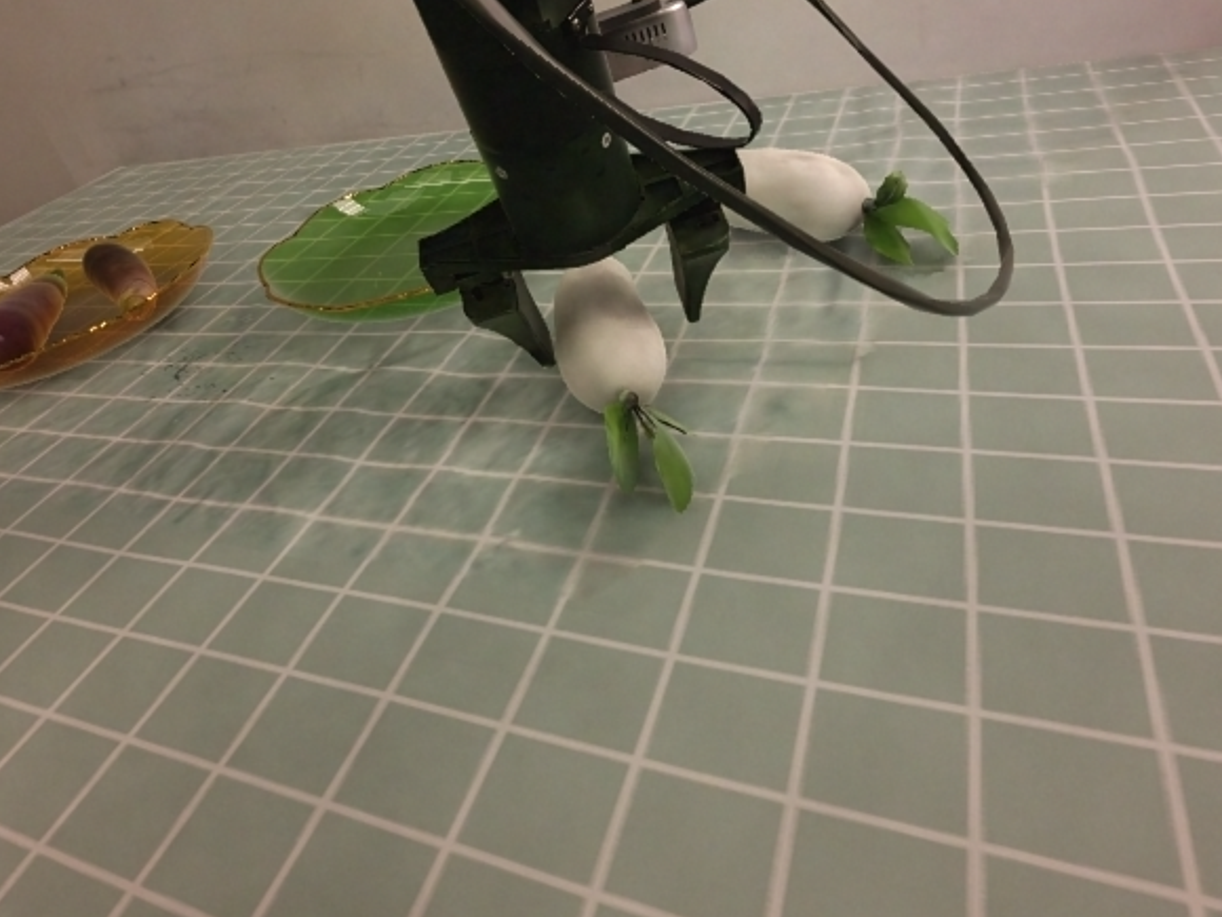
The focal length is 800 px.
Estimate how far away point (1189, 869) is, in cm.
19.7
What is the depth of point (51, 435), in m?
0.520
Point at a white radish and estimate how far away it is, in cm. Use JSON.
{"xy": [791, 184], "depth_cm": 48.4}
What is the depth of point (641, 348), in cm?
37.0
